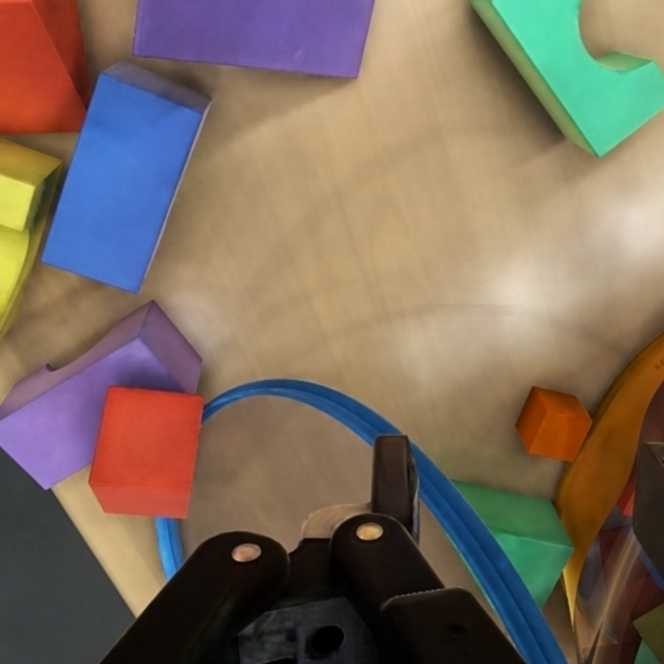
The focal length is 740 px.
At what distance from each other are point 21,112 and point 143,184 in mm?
58

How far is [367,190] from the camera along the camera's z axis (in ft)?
1.038

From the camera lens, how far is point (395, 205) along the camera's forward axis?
1.050ft

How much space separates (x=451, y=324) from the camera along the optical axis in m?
0.348

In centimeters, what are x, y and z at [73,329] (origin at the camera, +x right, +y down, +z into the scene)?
(-11.4, -0.2, 33.7)

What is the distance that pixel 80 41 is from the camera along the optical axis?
27.9cm

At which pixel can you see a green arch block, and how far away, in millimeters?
(517, 4), 251 millimeters

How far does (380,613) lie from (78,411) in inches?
9.48

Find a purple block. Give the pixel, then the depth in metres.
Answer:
(321, 18), 0.264 metres

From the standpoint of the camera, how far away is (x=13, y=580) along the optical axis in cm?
169.0

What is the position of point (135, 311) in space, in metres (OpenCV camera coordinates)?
(-0.085, -0.009, 0.331)

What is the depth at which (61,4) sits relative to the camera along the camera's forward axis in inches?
10.14

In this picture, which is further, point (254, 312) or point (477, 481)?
point (477, 481)

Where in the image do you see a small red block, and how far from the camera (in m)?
(144, 480), 0.284 m

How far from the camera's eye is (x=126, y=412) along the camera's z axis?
0.291 metres

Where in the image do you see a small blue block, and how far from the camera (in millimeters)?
[156, 111], 259 millimeters

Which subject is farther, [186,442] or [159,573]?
[159,573]

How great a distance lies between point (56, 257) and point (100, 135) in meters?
0.050

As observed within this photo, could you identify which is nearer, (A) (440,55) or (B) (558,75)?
(B) (558,75)

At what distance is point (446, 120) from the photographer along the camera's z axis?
30.4 centimetres

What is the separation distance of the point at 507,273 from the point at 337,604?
0.816 feet
